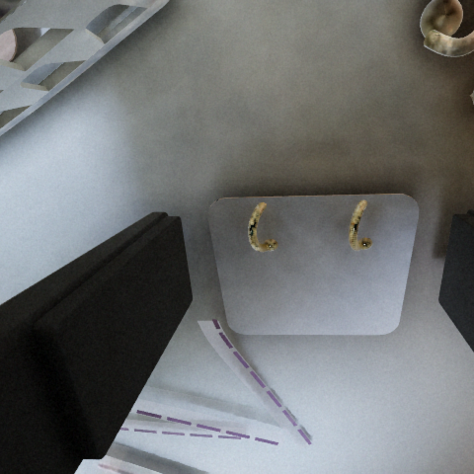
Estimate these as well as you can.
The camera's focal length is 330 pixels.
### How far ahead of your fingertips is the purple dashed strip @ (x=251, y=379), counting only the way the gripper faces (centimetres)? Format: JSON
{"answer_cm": 1.2}

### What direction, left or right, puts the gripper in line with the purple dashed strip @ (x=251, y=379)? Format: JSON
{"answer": "left"}

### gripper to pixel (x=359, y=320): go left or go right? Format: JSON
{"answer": "right"}

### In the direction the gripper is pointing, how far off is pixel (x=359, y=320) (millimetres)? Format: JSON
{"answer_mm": 10}

